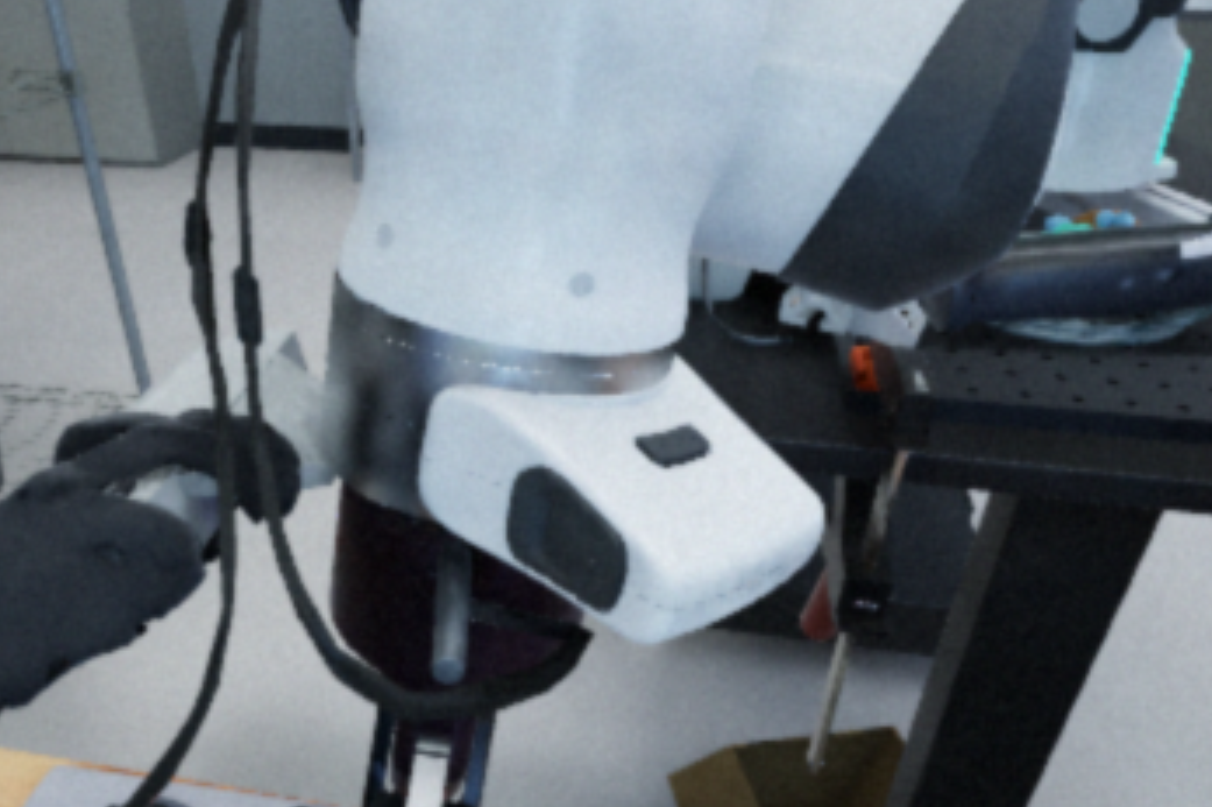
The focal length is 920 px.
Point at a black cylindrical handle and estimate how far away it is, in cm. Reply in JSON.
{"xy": [1147, 263], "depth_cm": 49.7}
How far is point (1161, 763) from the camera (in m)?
1.195
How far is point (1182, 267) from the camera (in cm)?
49.7
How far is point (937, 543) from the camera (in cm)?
135.2
